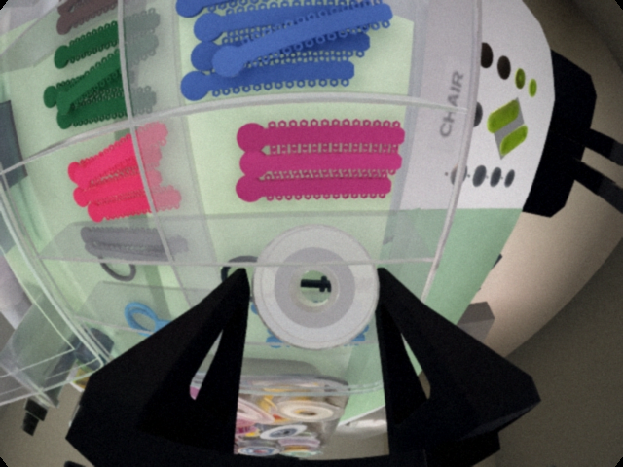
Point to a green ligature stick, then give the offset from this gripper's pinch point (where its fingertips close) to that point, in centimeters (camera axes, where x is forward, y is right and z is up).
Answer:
(48,94), offset (-4.6, -12.0, 8.3)

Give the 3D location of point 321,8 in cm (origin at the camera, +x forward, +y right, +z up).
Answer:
(6.1, 0.3, 7.0)

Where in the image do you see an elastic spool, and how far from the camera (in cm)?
(265, 449), 24.1 cm

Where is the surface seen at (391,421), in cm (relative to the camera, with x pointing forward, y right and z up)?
(7.7, 3.0, -6.9)

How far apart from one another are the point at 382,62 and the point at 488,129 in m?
0.07

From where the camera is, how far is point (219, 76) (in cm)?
7.3

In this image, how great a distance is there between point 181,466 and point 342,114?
104 millimetres

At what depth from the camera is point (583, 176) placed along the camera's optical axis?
1.292ft

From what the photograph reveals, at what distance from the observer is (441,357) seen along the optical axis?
5.0 centimetres

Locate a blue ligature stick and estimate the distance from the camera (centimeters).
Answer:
(204, 84), 7.4 centimeters

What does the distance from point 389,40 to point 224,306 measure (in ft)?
0.34

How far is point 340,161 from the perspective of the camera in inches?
3.59

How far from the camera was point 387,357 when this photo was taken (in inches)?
3.49

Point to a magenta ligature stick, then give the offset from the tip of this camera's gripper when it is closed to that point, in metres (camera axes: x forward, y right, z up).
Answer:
[252, 140], offset (-0.024, -0.020, 0.052)

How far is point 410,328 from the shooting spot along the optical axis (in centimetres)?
6.8

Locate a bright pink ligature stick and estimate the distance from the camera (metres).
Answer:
[81,173], 0.085 metres

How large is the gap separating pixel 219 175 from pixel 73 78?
0.08 metres

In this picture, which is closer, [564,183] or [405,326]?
[405,326]

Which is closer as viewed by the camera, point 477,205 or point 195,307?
point 195,307

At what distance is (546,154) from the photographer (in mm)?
534

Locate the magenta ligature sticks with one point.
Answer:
[315, 161]

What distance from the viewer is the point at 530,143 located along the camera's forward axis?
12.3cm
